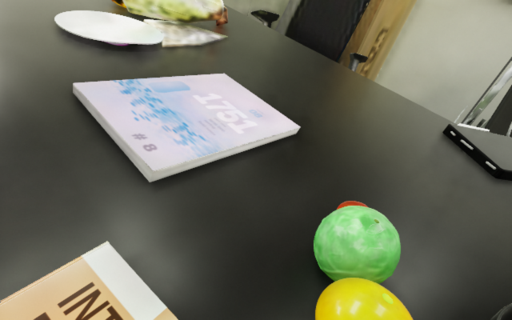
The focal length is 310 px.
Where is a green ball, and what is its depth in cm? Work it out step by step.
Location: (378, 252)
Opposite edges: (313, 241), (400, 246)
Span in pixels = sqrt((400 - 313)**2 + (246 - 241)**2) = 87 px
Actual span ~ 7.5 cm
Distance from the camera = focal length * actual span / span in pixels = 310 * 7.5 / 87 = 26.7 cm
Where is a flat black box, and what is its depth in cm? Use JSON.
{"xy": [486, 144], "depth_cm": 70.4}
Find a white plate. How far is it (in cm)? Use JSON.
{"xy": [118, 34], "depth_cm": 65.3}
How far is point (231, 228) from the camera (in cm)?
31.6
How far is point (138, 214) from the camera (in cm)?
29.6
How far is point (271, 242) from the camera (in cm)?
31.6
